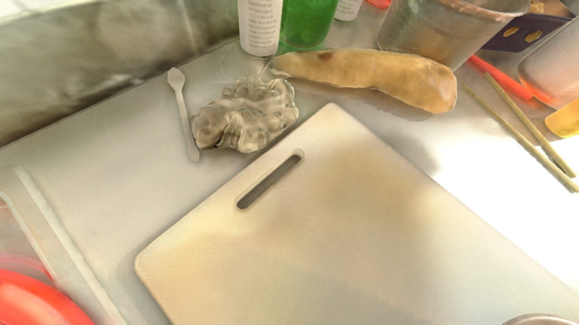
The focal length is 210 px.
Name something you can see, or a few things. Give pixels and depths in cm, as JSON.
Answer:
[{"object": "wooden chopstick", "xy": [546, 162], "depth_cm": 31.9}, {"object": "white shaker bottle", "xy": [255, 28], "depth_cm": 28.8}, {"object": "red utensil", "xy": [527, 94], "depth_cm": 38.6}]

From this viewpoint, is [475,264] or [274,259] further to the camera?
[475,264]

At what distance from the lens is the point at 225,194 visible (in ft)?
0.699

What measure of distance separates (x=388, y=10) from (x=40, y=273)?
2.086 ft

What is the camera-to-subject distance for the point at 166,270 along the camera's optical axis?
177 millimetres

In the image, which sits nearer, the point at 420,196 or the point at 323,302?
the point at 323,302

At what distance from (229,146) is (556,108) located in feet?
1.916

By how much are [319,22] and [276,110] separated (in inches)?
6.80

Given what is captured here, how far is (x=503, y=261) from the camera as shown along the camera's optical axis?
0.225m

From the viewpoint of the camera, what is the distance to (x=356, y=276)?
0.197 meters

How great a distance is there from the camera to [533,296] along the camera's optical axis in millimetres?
213

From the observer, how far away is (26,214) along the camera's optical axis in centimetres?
19.2

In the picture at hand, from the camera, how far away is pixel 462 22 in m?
0.283

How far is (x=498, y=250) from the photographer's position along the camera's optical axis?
0.755ft

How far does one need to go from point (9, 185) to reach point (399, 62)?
0.468 meters

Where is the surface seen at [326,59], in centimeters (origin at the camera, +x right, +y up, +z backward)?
(5.2, 14.5, -29.7)

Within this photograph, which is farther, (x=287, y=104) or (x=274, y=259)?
(x=287, y=104)

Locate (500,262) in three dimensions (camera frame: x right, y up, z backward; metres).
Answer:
(0.224, -0.107, -0.224)
